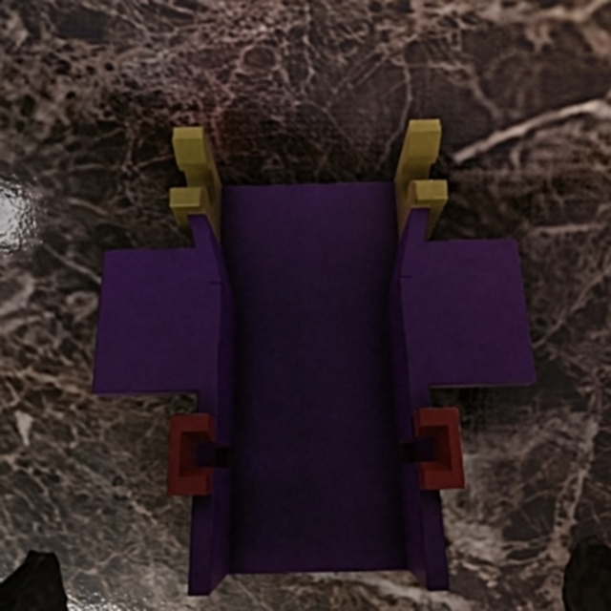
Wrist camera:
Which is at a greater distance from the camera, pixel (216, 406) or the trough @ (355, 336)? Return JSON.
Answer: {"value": "trough @ (355, 336)"}
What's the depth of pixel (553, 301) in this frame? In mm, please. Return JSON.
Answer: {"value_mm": 150}
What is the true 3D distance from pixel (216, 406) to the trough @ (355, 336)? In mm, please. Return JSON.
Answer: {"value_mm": 41}
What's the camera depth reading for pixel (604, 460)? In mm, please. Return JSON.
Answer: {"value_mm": 151}
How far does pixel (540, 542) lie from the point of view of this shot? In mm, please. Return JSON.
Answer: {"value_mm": 152}
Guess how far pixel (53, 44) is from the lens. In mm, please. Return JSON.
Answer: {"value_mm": 150}
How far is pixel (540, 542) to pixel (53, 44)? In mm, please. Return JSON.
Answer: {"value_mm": 186}
